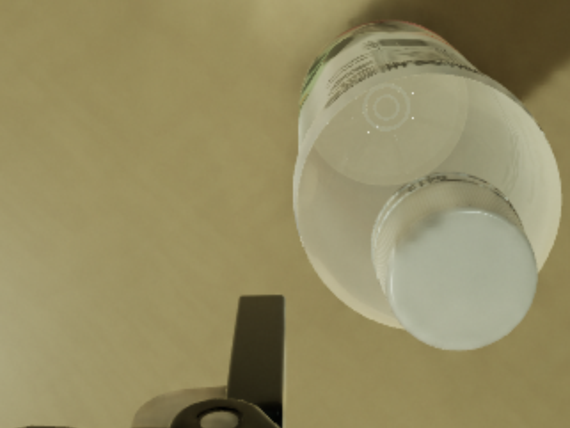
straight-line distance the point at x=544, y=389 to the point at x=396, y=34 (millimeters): 178
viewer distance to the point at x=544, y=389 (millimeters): 423
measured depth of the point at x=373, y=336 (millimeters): 418
